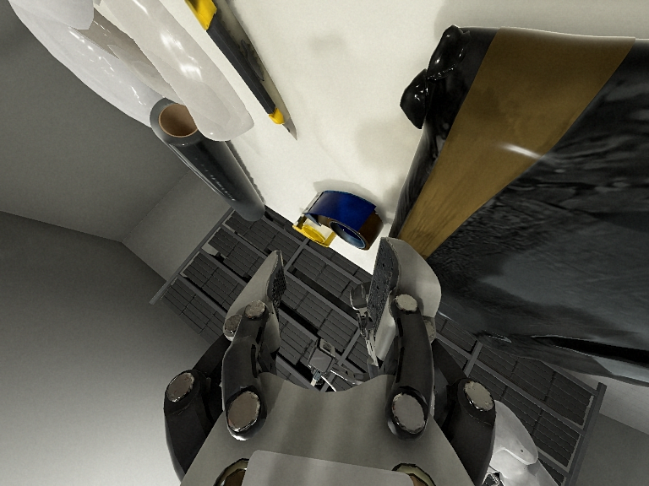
hey which is nearer the gripper tips, the crumpled plastic wrap at pixel column 190, row 73 or the brown tape roll at pixel column 368, row 232? brown tape roll
How far away does pixel column 621, row 43 sit from the point where this was shot? Answer in centimeters. Just the number. 7.0
Am I to the right of the blue tape dispenser at pixel column 359, row 210, meaning I should slide left? True or false? False.
